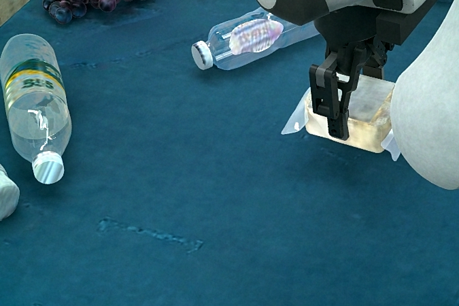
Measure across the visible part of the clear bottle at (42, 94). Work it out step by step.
True span ≈ 6.9 cm
Edge pixels: (4, 102), (65, 90)
Span in the image = √((65 − 4)² + (102 − 90)²) = 62 px
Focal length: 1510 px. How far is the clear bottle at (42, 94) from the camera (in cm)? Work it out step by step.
Depth = focal length × true span / span in the image = 1510 × 6.9 / 62 = 168.0 cm
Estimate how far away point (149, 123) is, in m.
1.683
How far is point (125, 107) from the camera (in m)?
1.709
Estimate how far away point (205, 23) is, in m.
1.820
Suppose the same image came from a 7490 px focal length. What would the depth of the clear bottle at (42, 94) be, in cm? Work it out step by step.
Depth = focal length × true span / span in the image = 7490 × 6.9 / 62 = 833.6 cm
